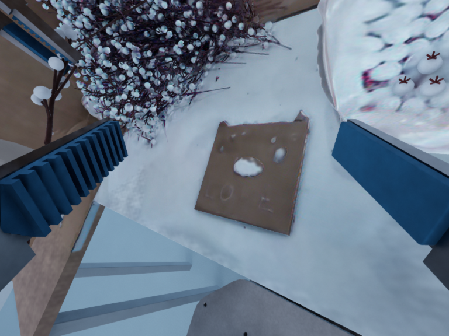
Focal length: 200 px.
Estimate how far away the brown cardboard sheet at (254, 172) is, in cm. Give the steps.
Real size ≈ 14.4 cm
Endpoints: (241, 222), (269, 122)
Apparent size = sqrt((269 - 241)^2 + (222 - 122)^2) = 104 px
Depth = focal length * real size / apparent size = 200 * 14.4 / 104 = 27.7 cm
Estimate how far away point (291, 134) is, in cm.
25.9
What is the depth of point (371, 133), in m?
0.068
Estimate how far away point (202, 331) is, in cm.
56.0
